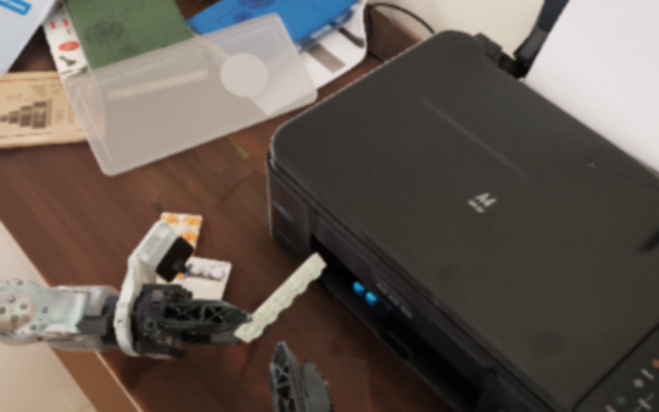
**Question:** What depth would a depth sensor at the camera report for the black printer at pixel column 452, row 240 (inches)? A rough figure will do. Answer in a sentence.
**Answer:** It's about 27 inches away.

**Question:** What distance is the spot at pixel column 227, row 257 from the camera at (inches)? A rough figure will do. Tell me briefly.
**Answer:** 34 inches, roughly.

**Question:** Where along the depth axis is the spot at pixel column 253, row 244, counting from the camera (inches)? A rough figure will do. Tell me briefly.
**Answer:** Estimated at 34 inches.

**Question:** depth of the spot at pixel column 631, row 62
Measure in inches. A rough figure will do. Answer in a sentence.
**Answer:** That's 31 inches.

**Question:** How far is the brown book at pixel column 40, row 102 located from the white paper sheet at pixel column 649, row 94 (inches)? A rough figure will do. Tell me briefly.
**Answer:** Best guess: 29 inches.

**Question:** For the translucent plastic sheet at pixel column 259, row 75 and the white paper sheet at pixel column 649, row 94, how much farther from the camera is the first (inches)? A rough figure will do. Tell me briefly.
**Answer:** About 9 inches further away.

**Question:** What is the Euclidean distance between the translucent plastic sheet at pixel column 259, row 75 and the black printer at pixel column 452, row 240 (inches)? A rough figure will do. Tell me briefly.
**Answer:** Around 17 inches.

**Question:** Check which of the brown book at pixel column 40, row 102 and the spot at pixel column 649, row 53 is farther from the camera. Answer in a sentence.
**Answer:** That's the brown book at pixel column 40, row 102.

